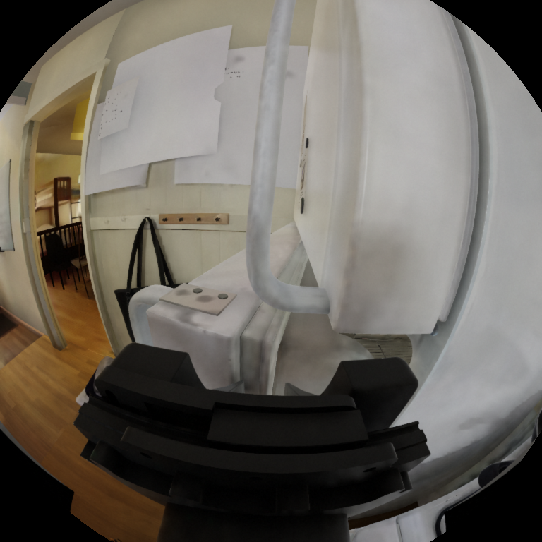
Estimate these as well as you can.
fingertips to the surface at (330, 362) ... 6 cm
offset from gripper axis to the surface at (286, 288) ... 1 cm to the right; 7 cm up
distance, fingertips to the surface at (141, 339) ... 13 cm
